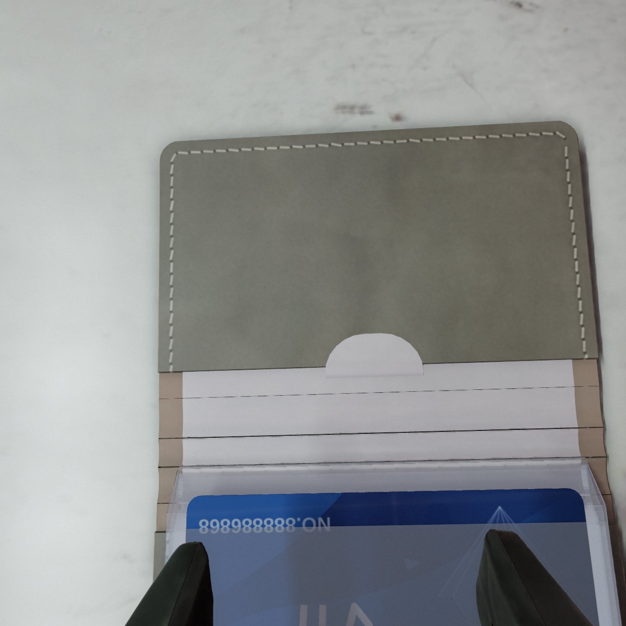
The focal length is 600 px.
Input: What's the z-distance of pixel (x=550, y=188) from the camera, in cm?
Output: It's 14.6 centimeters away.
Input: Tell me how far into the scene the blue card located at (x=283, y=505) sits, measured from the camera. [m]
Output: About 0.132 meters.
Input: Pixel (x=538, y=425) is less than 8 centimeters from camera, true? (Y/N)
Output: N
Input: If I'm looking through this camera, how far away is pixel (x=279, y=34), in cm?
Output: Maybe 17.0 centimeters.
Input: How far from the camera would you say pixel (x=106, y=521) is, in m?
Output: Looks like 0.144 meters.
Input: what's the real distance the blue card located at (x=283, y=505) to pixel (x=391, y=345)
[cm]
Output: It's about 4.4 centimeters.
